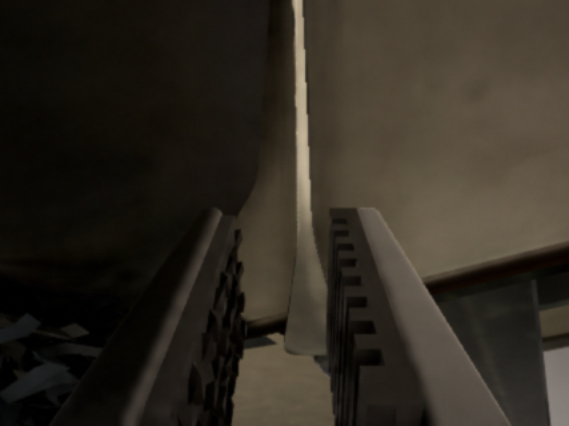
closer to camera: the metal utensil at (304,296) or the spot at pixel (177,93)? Answer in JSON. Answer: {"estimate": "spot at pixel (177,93)"}
How much deeper does the spot at pixel (383,204) sit in the image than the spot at pixel (76,156) (centimeters)? Answer in JSON. Answer: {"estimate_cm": 3.7}
Quick one: depth of the spot at pixel (281,268) (centimeters)? Answer in JSON. Answer: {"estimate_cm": 12.4}
What depth would a depth sensor at the camera report for the spot at pixel (443,171) (centimeters)? Answer in JSON. Answer: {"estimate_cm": 9.8}
Pick the nearer of the spot at pixel (185,20) and the spot at pixel (344,187). Answer in JSON. Answer: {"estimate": "spot at pixel (185,20)"}
Please determine how far apart the spot at pixel (443,171) and the metal utensil at (304,296) are. (Unit: centimeters) Answer in JSON. Answer: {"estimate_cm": 5.2}
